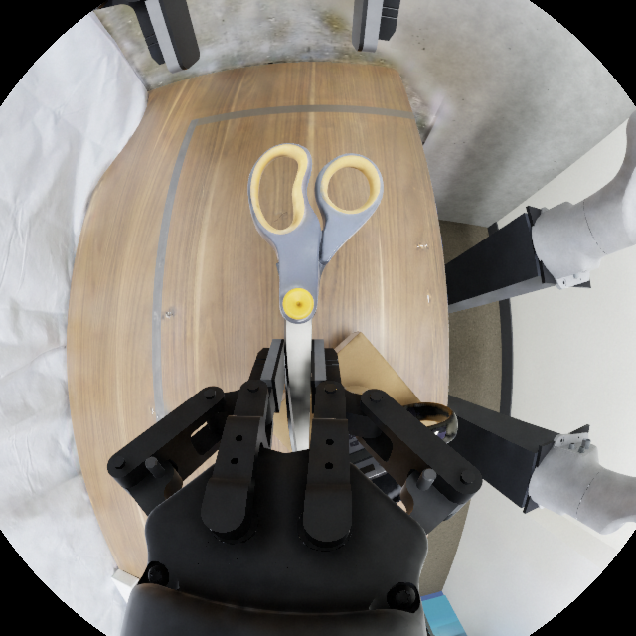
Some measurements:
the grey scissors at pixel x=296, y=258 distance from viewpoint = 138mm
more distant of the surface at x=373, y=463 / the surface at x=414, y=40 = the surface at x=414, y=40
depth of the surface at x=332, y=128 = 414mm
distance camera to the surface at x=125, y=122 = 391mm
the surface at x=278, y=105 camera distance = 422mm
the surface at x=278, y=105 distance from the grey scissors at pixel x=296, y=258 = 507mm
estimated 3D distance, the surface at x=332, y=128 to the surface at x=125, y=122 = 511mm
